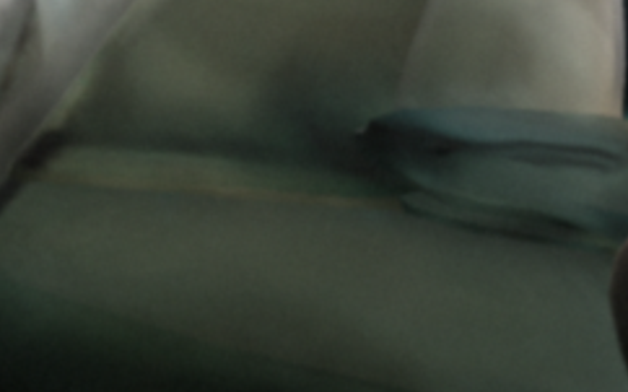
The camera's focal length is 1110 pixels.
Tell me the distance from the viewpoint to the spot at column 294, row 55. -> 88.3 cm
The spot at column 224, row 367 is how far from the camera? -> 63.3 cm
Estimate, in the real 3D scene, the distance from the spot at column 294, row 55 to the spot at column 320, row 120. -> 10.4 cm
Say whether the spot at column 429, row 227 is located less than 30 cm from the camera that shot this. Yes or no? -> No
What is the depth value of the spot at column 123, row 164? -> 77.1 cm
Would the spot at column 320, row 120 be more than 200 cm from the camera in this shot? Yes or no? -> No
